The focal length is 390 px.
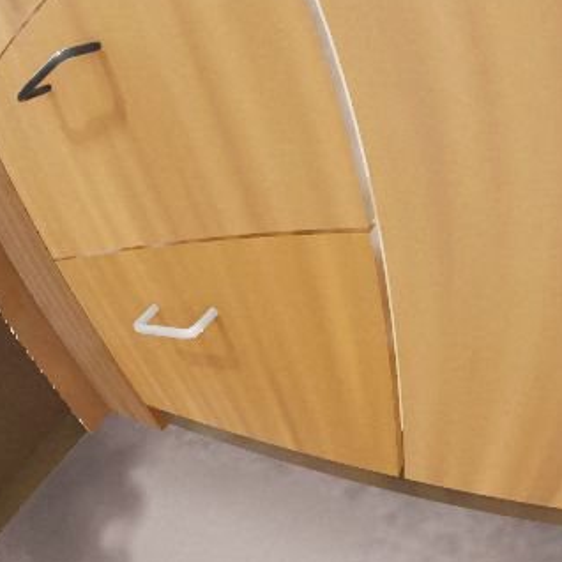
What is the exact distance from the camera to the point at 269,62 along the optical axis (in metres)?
0.222

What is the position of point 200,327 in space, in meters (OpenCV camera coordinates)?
(-0.078, 0.045, 0.367)

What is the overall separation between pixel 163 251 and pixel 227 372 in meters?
0.164

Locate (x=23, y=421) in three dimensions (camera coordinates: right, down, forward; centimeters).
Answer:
(-49.6, 25.5, 59.2)

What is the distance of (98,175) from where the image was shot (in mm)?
355

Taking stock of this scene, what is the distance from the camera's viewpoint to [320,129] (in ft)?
0.773

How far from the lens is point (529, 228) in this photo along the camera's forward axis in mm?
202

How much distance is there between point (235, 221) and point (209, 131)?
77 mm

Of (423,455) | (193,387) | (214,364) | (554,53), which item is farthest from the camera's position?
(193,387)

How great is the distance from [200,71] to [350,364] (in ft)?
0.888

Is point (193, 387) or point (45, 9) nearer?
point (45, 9)

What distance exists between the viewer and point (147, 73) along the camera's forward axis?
26.2 cm

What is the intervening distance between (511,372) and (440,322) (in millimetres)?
71

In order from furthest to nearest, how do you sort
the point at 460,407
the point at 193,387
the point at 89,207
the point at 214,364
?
the point at 193,387 → the point at 214,364 → the point at 89,207 → the point at 460,407

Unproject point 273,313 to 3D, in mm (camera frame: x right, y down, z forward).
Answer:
(-7, 30, 351)

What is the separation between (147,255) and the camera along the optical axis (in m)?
0.390

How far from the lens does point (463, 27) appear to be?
16.1 centimetres

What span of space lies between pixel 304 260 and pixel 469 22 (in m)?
0.206

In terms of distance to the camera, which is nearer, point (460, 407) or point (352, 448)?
point (460, 407)

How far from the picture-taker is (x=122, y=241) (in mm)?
397

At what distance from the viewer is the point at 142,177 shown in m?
0.330

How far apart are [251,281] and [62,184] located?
0.842 ft
